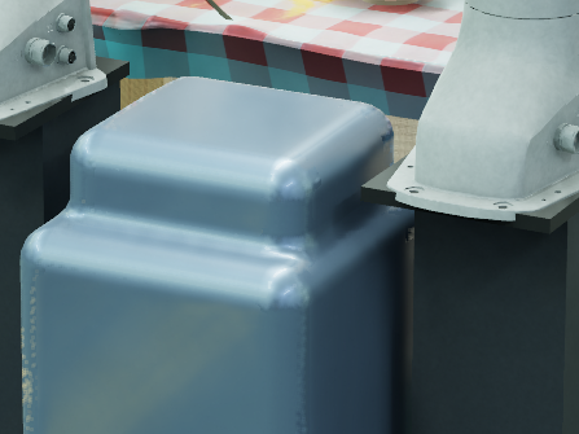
pixel (x=547, y=144) camera range: 3.55 m
pixel (x=525, y=347) distance from lens: 3.63 m
pixel (x=242, y=274) depth (from camera): 3.55 m
depth to pixel (x=483, y=97): 3.54 m
camera range to pixel (x=464, y=106): 3.54 m
